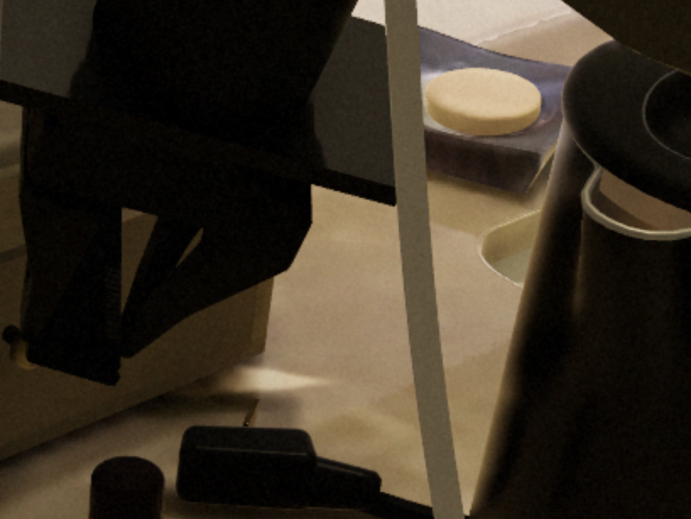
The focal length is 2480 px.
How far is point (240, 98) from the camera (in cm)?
58.2
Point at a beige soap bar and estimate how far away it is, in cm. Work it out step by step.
Location: (480, 103)
Opposite edges: (424, 101), (540, 101)
Size in pixels = 540 - 424 = 116 px
Actual size ≈ 4.9 cm
Distance = focal length · actual size / size in pixels = 2480 · 4.9 / 116 = 104.8 cm
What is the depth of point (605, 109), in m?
0.68
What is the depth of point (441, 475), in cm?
47.9
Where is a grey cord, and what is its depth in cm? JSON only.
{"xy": [399, 24], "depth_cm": 45.1}
